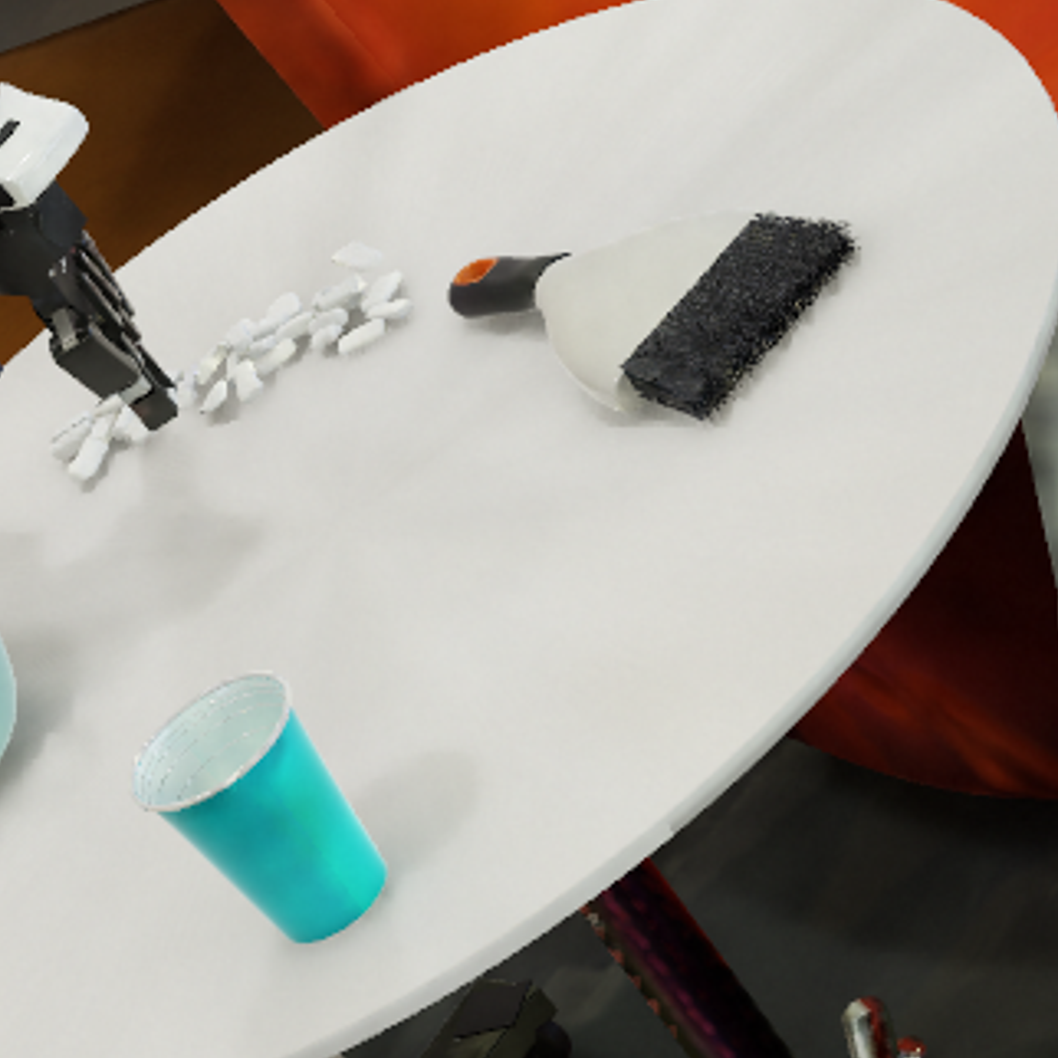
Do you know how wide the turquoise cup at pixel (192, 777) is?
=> Probably around 0.08 m.
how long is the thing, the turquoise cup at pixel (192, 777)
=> It's about 0.14 m long.
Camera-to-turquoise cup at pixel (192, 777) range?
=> 3.09 m.
